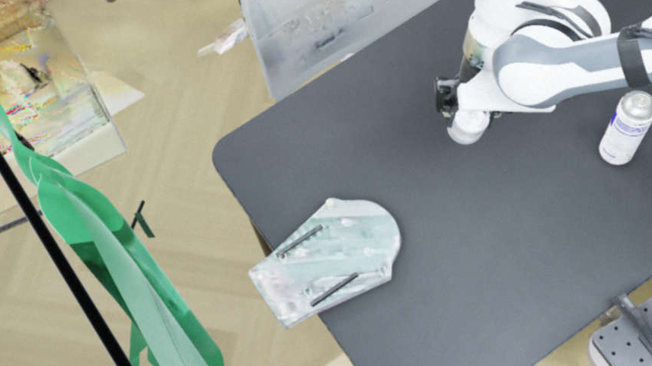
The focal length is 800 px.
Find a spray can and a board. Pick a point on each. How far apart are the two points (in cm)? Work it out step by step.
Spray can: pixel (628, 135), depth ≈ 136.8 cm
Board: pixel (357, 229), depth ≈ 145.2 cm
Difference in the image plane ≈ 48.8 cm
Depth difference = 145.2 - 136.8 = 8.4 cm
Straight-line distance = √(difference in the image plane² + depth difference²) = √(48.8² + 8.4²) = 49.5 cm
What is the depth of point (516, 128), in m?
1.530
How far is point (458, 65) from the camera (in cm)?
161.7
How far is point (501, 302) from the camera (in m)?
1.374
